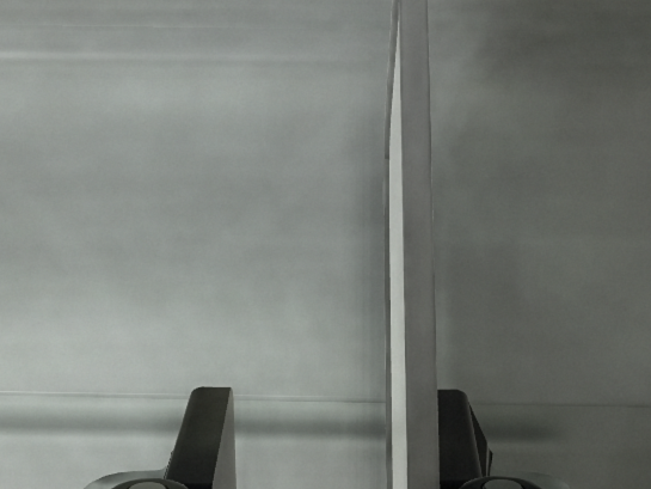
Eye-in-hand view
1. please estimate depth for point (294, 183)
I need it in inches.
Point (294, 183) sits about 10.4 inches away.
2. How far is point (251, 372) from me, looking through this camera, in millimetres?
Maybe 252 millimetres.
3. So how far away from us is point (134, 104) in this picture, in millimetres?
It's about 272 millimetres away.
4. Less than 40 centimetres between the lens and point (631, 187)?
Yes
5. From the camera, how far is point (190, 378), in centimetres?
It's 25.2 centimetres away.
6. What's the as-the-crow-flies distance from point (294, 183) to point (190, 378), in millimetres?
Approximately 48 millimetres.
